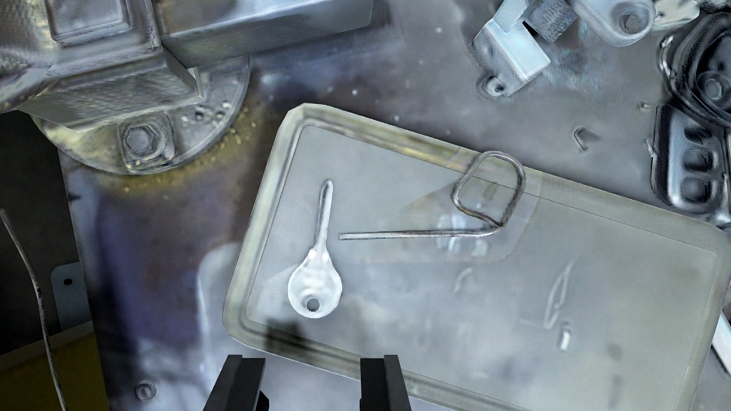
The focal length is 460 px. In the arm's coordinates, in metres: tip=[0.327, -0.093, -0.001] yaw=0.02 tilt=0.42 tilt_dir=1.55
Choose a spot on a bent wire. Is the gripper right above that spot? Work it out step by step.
Bent wire: pixel (485, 218)
Going straight down, the gripper lands at: (318, 354)
Gap right in the picture ≈ 0.066 m
Gap up in the picture ≈ 0.054 m
Picture right, in the arm's axes = (cos(yaw), sin(yaw)) = (cos(0.02), sin(0.02)) = (1.000, 0.020)
Picture up, in the arm's axes = (-sin(yaw), cos(yaw)) = (-0.020, 1.000)
Move = gap right × picture right + gap up × picture up = 0.066 × (1.000, 0.020) + 0.054 × (-0.020, 1.000) = (0.065, 0.055) m
Goal = tip + move = (0.327, -0.093) + (0.065, 0.055) = (0.392, -0.038) m
Length of the move = √(0.065² + 0.055²) = 0.085 m
Lined up (within 0.02 m)? 0.085 ≥ 0.02, so no
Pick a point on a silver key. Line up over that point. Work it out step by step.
Silver key: pixel (314, 274)
Going straight down, the gripper lands at: (318, 354)
Gap right in the picture ≈ -0.001 m
Gap up in the picture ≈ 0.032 m
Picture right, in the arm's axes = (cos(yaw), sin(yaw)) = (cos(0.02), sin(0.02)) = (1.000, 0.020)
Picture up, in the arm's axes = (-sin(yaw), cos(yaw)) = (-0.020, 1.000)
Move = gap right × picture right + gap up × picture up = -0.001 × (1.000, 0.020) + 0.032 × (-0.020, 1.000) = (-0.002, 0.032) m
Goal = tip + move = (0.327, -0.093) + (-0.002, 0.032) = (0.325, -0.061) m
Length of the move = √((-0.002)² + 0.032²) = 0.032 m
Lined up before moving (within 0.02 m)? 0.032 ≥ 0.02, so no
